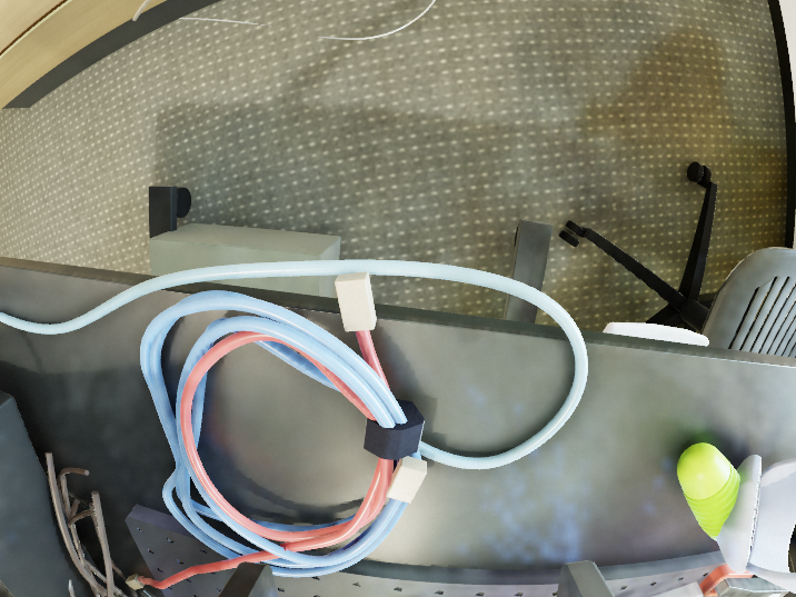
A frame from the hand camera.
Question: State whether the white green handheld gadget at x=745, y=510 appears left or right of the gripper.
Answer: Pretty sure it's right.

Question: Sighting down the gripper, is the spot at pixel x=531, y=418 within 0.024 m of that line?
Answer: No

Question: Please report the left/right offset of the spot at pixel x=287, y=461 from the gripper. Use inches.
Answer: 2.7 in to the left or so.

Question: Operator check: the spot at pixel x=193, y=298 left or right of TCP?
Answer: Left, that's it.

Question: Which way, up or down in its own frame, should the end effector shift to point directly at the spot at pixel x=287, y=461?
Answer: It's down.

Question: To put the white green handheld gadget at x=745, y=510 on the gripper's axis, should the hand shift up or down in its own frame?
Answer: Move the gripper down.

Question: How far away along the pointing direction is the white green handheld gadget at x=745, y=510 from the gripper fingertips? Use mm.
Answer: Around 79 mm forward.

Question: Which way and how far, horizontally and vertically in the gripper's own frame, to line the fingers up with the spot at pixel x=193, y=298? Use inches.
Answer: The gripper should go 3.6 in to the left and 2.4 in up.

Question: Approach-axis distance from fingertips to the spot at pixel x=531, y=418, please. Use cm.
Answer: The spot at pixel x=531, y=418: 11.0 cm.

